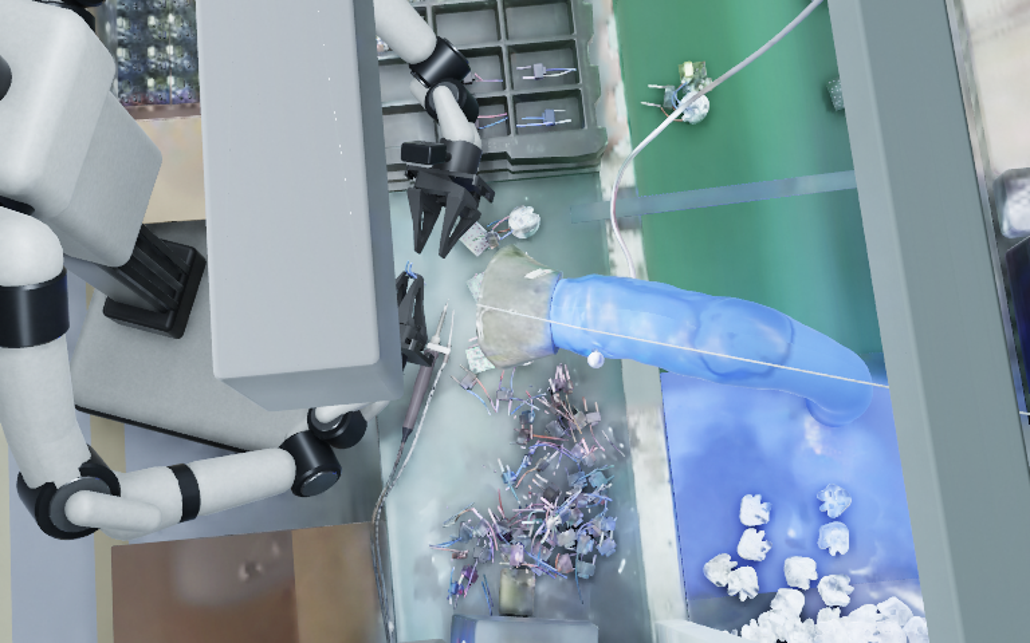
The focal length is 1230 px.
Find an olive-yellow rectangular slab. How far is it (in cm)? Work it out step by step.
Location: (512, 594)
Endpoints: (515, 614), (518, 569)
Apparent span = sqrt((518 - 515)^2 + (614 - 569)^2) = 45 px
True span: about 5.7 cm
Depth = focal length * true span / apparent span = 1230 * 5.7 / 45 = 155.8 cm
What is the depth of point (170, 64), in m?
2.47
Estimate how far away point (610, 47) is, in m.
1.74
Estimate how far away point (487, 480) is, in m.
1.62
